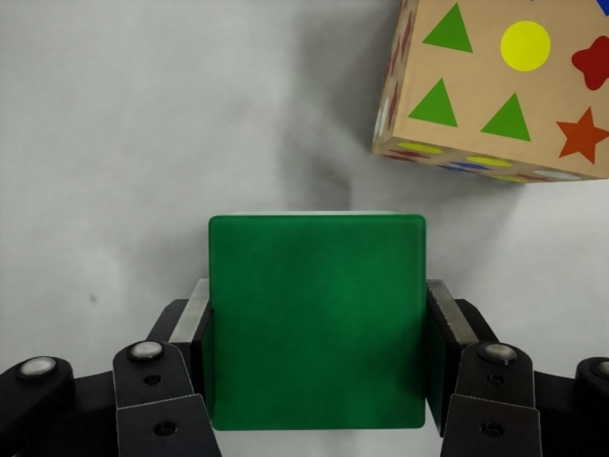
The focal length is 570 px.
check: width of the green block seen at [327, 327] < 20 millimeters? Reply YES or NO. NO
